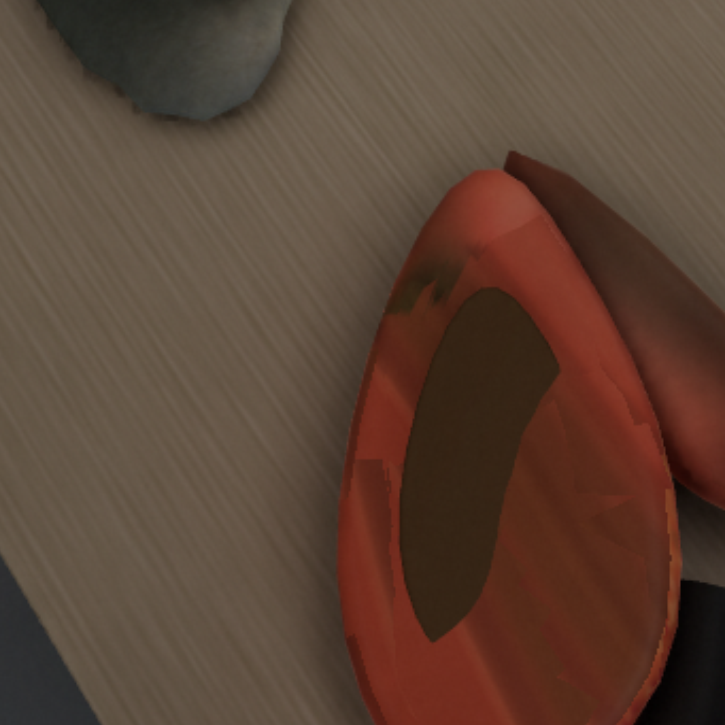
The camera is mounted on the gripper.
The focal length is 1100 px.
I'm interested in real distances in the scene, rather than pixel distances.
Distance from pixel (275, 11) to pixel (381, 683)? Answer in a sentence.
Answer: From pixel (381, 683) to pixel (275, 11) it is 178 millimetres.
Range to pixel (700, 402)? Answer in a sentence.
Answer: The z-distance from the camera to pixel (700, 402) is 214 millimetres.
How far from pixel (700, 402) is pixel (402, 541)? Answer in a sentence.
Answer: The distance of pixel (402, 541) from pixel (700, 402) is about 65 millimetres.
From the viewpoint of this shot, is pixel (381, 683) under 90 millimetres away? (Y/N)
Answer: N
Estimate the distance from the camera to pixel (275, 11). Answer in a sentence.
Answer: The camera's distance to pixel (275, 11) comes out to 298 millimetres.
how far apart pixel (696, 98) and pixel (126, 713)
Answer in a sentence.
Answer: Pixel (126, 713) lies at a distance from pixel (696, 98) of about 203 millimetres.
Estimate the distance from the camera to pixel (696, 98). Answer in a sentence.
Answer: Pixel (696, 98) sits 282 millimetres from the camera.
